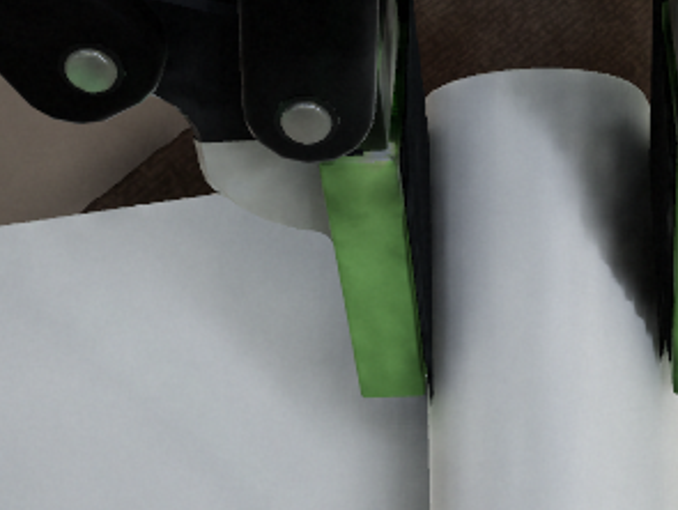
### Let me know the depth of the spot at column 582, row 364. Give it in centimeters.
About 17.1 centimeters.

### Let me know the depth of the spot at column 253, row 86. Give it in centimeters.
About 14.9 centimeters.

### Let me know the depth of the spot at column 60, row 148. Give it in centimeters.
About 34.1 centimeters.

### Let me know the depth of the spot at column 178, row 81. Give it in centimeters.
About 15.6 centimeters.

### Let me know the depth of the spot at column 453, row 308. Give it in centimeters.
About 17.7 centimeters.

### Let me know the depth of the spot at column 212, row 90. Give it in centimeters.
About 15.7 centimeters.

